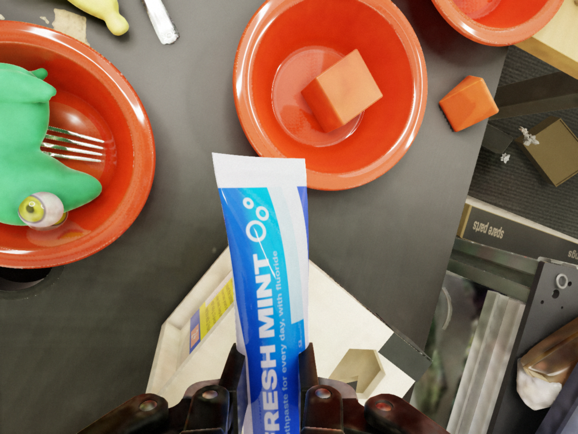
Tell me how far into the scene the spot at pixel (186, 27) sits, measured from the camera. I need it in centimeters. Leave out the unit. 32.7
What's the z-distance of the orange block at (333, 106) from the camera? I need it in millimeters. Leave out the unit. 320
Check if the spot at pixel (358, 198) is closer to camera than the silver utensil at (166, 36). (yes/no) No.
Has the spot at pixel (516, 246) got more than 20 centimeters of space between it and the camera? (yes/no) Yes.
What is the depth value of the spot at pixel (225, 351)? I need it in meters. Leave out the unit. 0.229
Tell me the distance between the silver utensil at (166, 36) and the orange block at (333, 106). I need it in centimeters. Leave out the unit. 15.7
